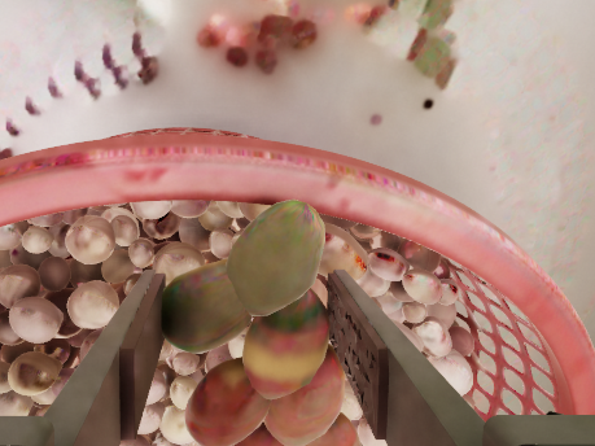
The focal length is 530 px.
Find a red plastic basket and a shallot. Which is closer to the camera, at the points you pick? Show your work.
Red plastic basket: pixel (33, 186), depth ~ 16.2 cm
Shallot: pixel (35, 319), depth ~ 23.1 cm
Depths: 16.2 < 23.1
Closer: red plastic basket
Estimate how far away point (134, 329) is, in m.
0.116
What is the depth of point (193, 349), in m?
0.149
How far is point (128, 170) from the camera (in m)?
0.162
